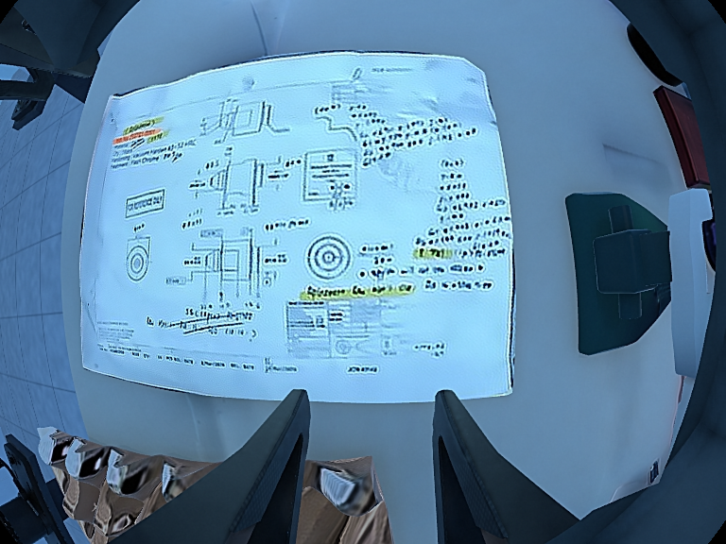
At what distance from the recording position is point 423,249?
155 mm

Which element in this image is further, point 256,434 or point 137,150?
point 137,150

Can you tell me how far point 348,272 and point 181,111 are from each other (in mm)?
163

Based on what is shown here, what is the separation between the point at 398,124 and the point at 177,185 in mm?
141

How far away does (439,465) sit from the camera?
0.080 m

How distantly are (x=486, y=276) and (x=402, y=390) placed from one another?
0.076 meters

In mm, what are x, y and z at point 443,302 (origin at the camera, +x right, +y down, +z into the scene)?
(42, 16, 154)

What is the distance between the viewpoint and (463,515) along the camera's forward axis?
6.8cm

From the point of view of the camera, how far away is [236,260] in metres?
0.157

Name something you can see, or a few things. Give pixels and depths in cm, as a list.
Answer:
- micrometer stand (643, 252): 10.7 cm
- technical drawing sheet (370, 172): 15.8 cm

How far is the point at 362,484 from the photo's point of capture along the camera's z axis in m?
0.114

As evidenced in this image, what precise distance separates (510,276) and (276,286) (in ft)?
0.418

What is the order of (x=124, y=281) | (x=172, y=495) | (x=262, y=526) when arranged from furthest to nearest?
(x=124, y=281) > (x=172, y=495) > (x=262, y=526)

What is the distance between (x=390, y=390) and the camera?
15.2 cm

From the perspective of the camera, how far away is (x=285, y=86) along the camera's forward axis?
16.3 cm

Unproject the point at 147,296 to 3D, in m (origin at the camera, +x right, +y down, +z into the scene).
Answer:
(-0.135, 0.015, 0.157)

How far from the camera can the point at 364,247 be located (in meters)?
0.156

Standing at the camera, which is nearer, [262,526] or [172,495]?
[262,526]
